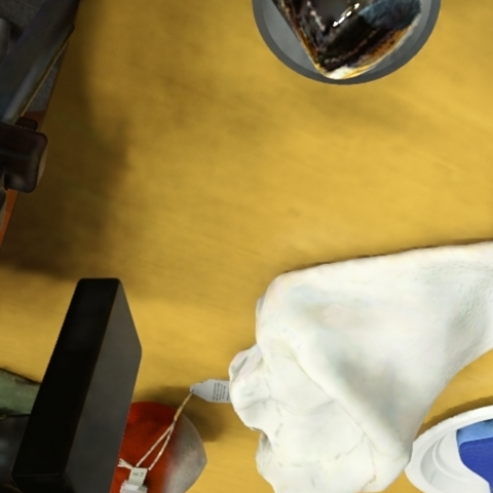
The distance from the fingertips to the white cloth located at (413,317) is 0.275 metres.
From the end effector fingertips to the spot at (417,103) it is 0.214 metres.
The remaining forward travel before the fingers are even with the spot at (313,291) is 0.172 metres.
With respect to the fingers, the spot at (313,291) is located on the left.
